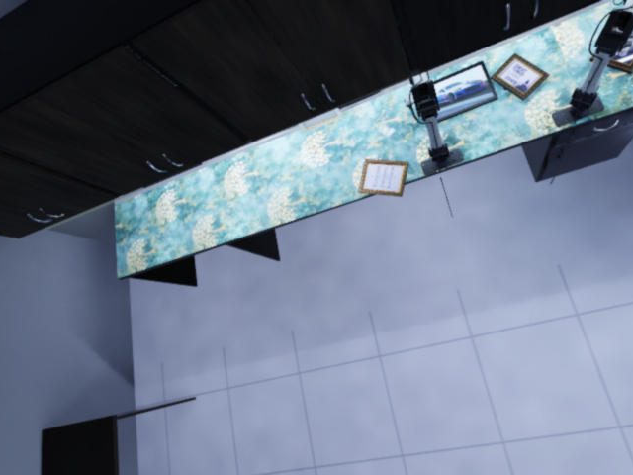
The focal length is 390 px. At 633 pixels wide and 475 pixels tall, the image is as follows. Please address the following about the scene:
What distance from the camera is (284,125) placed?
1.576m

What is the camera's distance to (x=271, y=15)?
3.542ft

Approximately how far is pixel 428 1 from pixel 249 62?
566 mm

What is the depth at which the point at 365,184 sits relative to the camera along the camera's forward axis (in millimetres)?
2031

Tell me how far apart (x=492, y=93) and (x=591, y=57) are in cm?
43.6

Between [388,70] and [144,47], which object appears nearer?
[144,47]

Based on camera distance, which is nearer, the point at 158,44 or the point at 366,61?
the point at 158,44

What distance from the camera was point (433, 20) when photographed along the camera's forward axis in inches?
46.76

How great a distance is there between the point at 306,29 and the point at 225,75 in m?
0.304

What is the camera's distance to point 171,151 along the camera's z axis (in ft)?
5.307

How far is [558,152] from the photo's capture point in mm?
1951

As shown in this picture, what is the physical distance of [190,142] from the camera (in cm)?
157.5

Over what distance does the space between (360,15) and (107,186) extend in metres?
1.314

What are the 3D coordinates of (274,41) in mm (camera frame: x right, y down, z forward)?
(-123, -585, 1166)

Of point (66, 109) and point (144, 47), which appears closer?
point (144, 47)

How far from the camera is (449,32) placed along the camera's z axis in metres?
1.245

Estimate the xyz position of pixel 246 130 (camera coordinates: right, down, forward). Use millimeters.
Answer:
(-274, -428, 1564)
